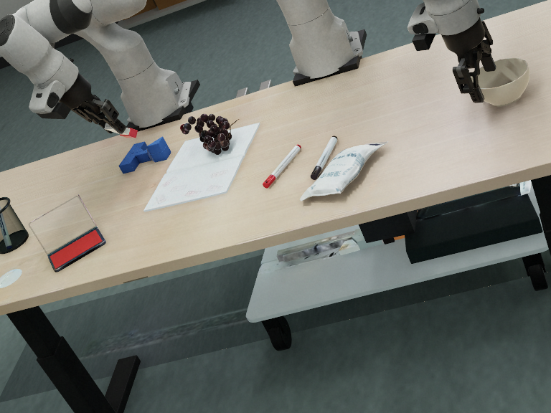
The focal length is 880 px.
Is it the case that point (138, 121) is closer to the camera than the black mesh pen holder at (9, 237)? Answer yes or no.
no
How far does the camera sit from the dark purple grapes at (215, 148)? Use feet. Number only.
6.6
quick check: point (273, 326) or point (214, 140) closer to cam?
point (214, 140)
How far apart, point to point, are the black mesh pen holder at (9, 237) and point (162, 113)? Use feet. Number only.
1.8
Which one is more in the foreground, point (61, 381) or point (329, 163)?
point (329, 163)
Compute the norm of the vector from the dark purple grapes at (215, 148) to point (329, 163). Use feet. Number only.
1.2
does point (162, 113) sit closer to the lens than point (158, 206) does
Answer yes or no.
no
